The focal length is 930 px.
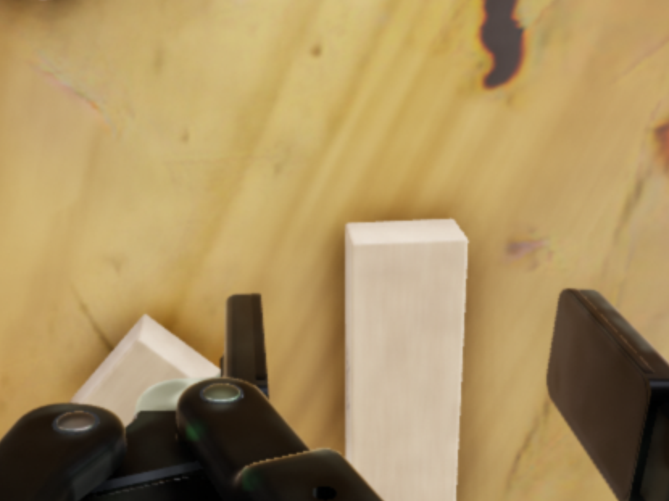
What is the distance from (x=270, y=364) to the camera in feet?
0.741

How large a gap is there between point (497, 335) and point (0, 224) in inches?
4.74

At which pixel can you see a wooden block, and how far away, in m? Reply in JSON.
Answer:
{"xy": [394, 414], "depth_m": 0.216}

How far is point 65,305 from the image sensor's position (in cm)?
21.6

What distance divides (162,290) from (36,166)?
4.1cm

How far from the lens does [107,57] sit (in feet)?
0.650

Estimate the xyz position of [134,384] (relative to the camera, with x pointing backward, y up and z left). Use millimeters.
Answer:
(-208, -30, 45)

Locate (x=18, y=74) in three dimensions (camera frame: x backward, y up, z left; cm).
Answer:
(-19.7, 3.8, 6.8)

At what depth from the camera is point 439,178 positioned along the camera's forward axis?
0.215 m

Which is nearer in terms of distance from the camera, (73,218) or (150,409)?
(150,409)

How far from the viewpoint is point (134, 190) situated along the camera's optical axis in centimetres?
20.8

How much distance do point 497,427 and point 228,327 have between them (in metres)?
0.111

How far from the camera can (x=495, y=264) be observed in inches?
8.77

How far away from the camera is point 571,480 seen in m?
0.244

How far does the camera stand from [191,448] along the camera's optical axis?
11.5cm

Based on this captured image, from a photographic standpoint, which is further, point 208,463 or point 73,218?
point 73,218

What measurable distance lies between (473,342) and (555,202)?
0.126ft
